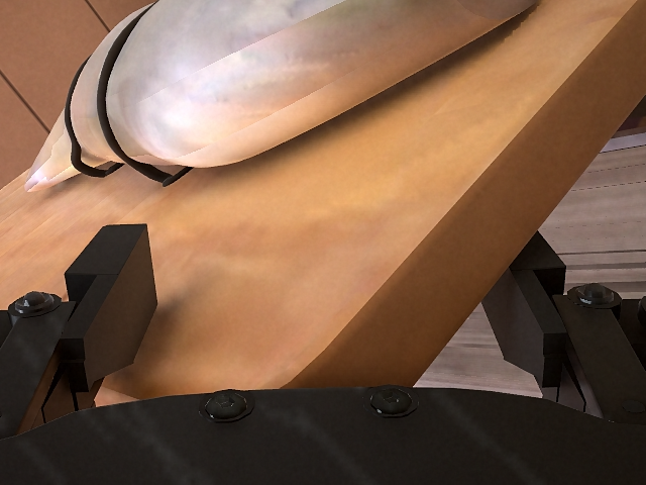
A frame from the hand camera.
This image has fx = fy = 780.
(1) Could you figure out which of the spot at <296, 324> and the spot at <416, 453> is farther away?
A) the spot at <416, 453>
B) the spot at <296, 324>
Solution: B
(2) I want to know how far the spot at <463, 143> is from the camera.
A) 0.5 inches
B) 2.2 inches
C) 4.5 inches
D) 1.1 inches
Solution: C
(3) How far does the spot at <242, 345> sit from the spot at <296, 324>? In inches, please.
Solution: 0.3 inches
(4) Give me the depth of the spot at <377, 405>.
A) 2.7 inches
B) 1.3 inches
Solution: A
(5) Is the separation between the spot at <634, 285> and the camera under 17 inches?
A) Yes
B) No
Solution: A
(6) Which of the spot at <384, 134> or the spot at <242, 345> is the shorter distance from the camera?
A) the spot at <242, 345>
B) the spot at <384, 134>
Solution: A
(7) Compute the norm of the vector from the spot at <416, 453> to the spot at <377, 405>. In inches, please.
Solution: 0.3 inches
